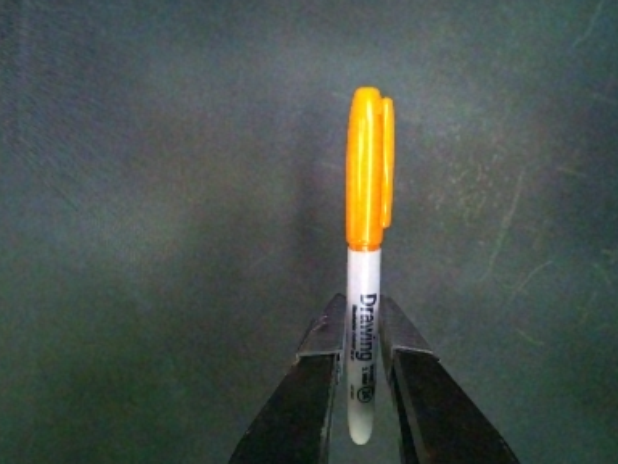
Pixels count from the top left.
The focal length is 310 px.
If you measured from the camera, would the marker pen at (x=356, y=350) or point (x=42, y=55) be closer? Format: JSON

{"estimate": "marker pen at (x=356, y=350)"}

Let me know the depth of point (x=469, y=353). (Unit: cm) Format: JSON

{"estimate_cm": 20.6}

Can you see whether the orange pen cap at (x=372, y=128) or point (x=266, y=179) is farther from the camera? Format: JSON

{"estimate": "point (x=266, y=179)"}

